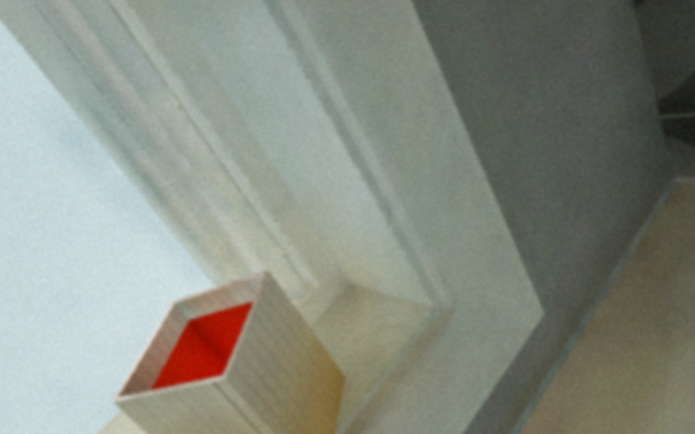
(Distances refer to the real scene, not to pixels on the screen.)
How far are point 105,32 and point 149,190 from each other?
0.264 ft

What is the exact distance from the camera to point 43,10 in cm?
22.8

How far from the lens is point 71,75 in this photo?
237 millimetres

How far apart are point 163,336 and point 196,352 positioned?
0.025 meters

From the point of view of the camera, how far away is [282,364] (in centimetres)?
22.7

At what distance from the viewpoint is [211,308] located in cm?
26.2

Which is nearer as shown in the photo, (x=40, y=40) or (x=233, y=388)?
(x=233, y=388)

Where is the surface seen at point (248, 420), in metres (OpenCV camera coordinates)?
(-0.041, 0.083, 0.204)

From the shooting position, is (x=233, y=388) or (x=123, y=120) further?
(x=123, y=120)

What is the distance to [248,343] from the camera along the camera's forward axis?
0.690 feet

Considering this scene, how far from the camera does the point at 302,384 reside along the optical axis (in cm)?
23.7

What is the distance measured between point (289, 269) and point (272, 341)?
0.332ft

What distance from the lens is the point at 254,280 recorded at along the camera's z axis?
0.246m

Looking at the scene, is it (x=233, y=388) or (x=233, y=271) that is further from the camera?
(x=233, y=271)

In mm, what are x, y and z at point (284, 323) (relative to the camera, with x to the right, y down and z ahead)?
(-31, 51, 240)

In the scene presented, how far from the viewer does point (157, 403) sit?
0.684ft

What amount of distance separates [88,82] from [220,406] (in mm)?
166
